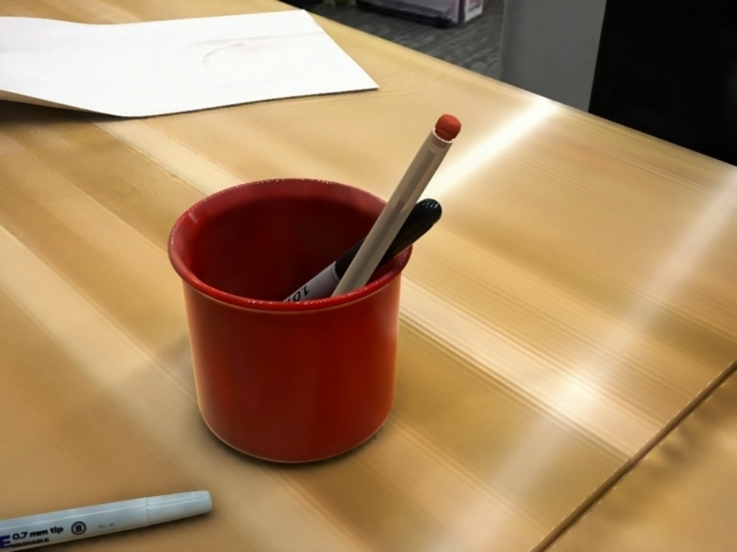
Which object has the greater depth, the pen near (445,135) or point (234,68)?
point (234,68)
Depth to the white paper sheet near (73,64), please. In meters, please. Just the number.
0.655
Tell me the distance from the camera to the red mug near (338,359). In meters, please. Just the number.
0.290
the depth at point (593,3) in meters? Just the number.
1.812
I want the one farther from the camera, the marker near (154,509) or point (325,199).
point (325,199)
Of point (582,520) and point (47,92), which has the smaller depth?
point (582,520)
